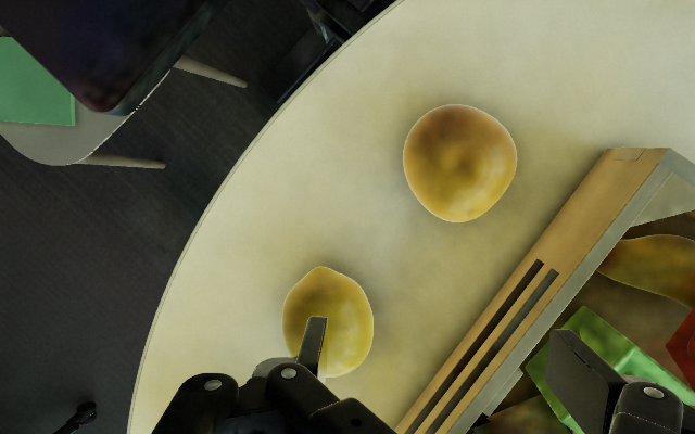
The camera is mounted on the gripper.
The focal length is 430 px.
the surface at column 27, row 101–the yellow orange fruit at column 464, row 143 distance: 1022 mm
est. distance the surface at column 395, row 225 to the surface at column 565, row 367: 140 mm
distance from camera to the surface at column 565, row 367: 143 mm
the yellow orange fruit at column 464, row 143 z distance from camera: 206 mm
